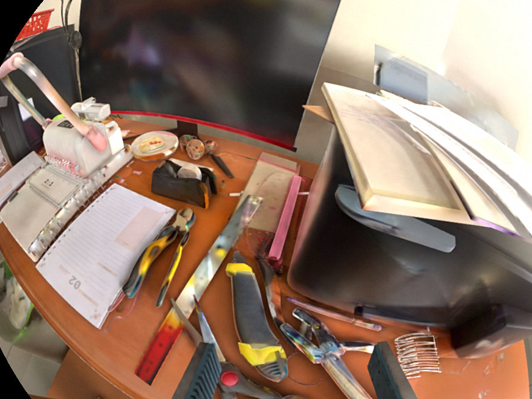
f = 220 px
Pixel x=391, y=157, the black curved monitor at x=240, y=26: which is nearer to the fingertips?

My pick is pixel x=391, y=157.

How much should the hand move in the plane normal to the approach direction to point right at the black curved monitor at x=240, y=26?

It's 7.8 cm left and 32.8 cm up.

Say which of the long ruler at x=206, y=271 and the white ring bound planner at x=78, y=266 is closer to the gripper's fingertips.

The answer is the long ruler.

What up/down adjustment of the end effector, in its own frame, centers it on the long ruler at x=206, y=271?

It's 2.8 cm down.

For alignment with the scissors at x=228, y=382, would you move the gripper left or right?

Pretty sure it's left.

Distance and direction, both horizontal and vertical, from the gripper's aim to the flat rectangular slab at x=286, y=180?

1.0 cm left and 7.3 cm up, roughly.

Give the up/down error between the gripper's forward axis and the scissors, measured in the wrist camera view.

Should be 9.7 cm down.

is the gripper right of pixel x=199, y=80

Yep

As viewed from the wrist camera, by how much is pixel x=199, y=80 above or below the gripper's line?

Move 26.2 cm up.

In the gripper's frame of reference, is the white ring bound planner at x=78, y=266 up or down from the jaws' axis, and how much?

It's 1.4 cm down in the gripper's frame.

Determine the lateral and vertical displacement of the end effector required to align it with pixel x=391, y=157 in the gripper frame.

Shift 6.0 cm right and 11.1 cm up.

